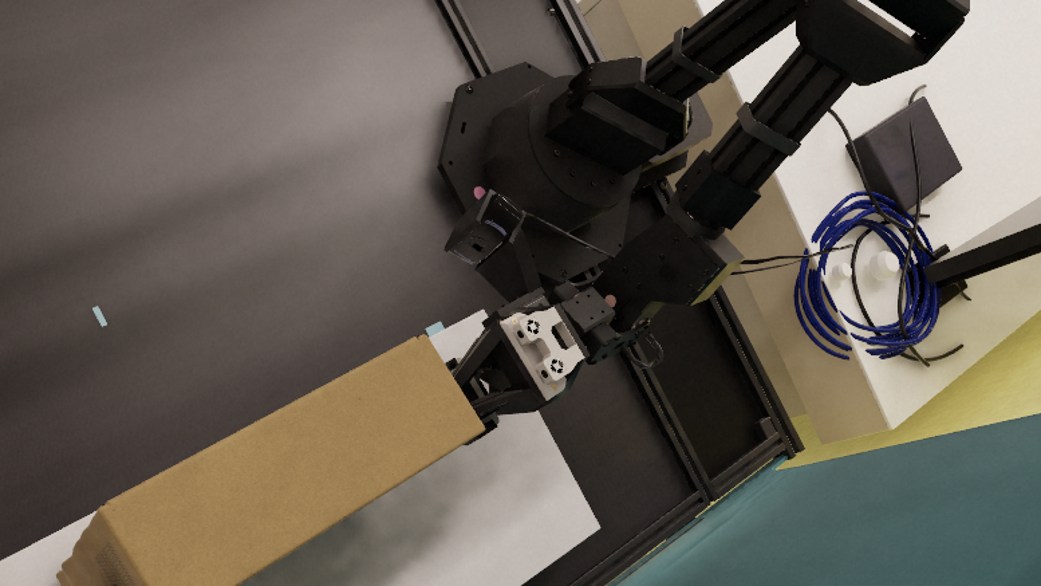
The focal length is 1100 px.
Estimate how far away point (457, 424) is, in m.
0.648
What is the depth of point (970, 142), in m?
1.519
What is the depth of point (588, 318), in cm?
79.1
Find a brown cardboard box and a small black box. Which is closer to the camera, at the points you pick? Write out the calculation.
Brown cardboard box: pixel (331, 431), depth: about 61.0 cm
Small black box: pixel (935, 152), depth: about 141.6 cm
Compare the depths: 61.0 < 141.6
Closer to the camera: brown cardboard box
